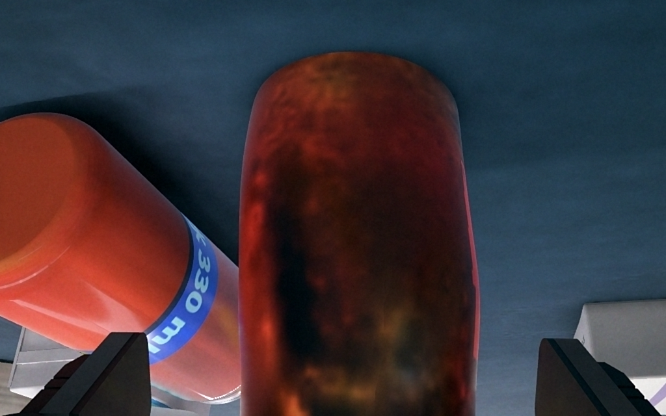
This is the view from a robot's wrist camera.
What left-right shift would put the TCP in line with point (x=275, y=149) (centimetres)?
1.6 left
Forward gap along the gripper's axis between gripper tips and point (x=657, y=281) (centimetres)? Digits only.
14.5
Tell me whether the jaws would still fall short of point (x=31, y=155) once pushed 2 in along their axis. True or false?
False.
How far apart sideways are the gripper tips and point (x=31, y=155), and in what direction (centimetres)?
8.4 left
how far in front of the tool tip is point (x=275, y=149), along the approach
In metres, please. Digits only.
0.019
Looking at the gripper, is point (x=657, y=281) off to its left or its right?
right
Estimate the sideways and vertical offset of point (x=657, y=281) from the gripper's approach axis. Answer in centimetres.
13.9 right / 2.8 down
